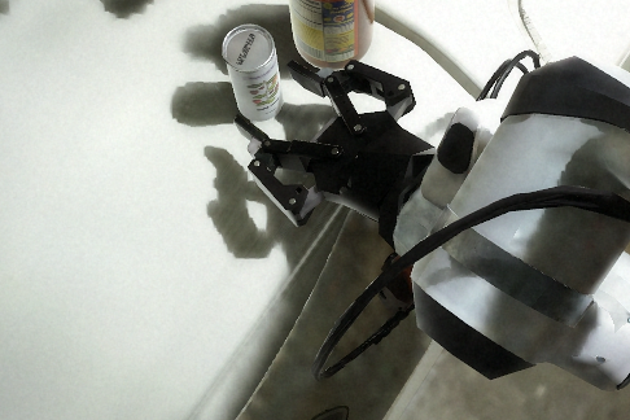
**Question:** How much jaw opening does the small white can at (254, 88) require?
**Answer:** About 0.039 m.

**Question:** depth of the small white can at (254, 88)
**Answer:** About 0.690 m.

